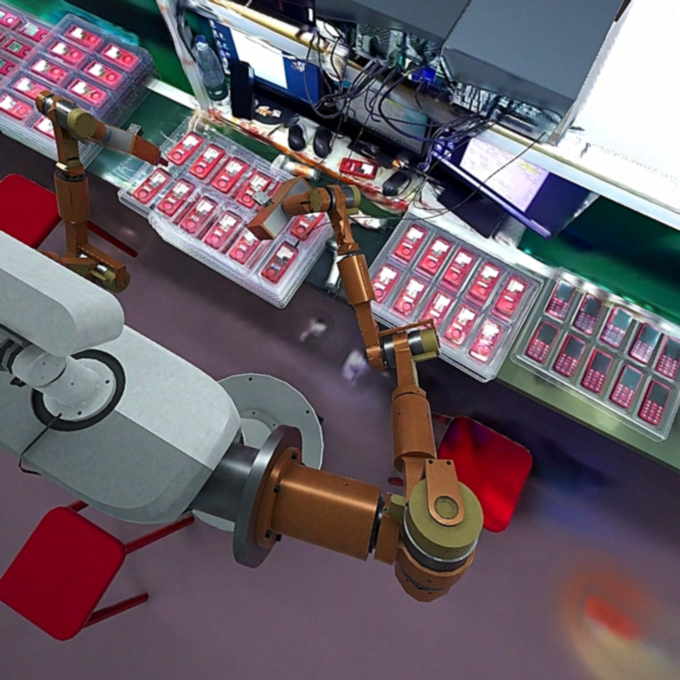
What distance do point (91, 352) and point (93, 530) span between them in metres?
1.053

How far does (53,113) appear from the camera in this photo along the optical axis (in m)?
0.714

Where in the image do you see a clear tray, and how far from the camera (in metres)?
(178,171), 1.048 metres

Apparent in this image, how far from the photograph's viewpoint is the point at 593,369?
3.362 feet

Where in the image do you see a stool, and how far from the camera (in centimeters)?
(71, 582), 113.9 centimeters

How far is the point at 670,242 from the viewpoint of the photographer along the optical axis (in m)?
1.168

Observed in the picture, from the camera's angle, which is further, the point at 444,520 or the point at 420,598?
the point at 420,598

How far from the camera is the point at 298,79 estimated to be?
1.073 m

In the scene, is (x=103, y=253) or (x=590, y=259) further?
(x=590, y=259)

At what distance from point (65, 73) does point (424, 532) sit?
1585 mm

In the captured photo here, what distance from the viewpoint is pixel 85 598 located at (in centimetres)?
112.8

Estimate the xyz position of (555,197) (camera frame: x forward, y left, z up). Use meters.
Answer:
(0.955, -0.537, 0.354)

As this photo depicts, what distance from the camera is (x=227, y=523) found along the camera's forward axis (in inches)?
51.30

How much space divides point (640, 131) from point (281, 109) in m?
0.963

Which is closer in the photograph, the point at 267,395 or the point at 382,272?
the point at 382,272

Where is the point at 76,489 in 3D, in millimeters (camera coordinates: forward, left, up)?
(368, 253, -143)

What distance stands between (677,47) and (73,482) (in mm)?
1224

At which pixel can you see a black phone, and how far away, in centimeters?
(244, 86), 114.3 centimeters

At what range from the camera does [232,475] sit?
45.0 cm

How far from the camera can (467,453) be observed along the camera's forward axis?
4.088 ft
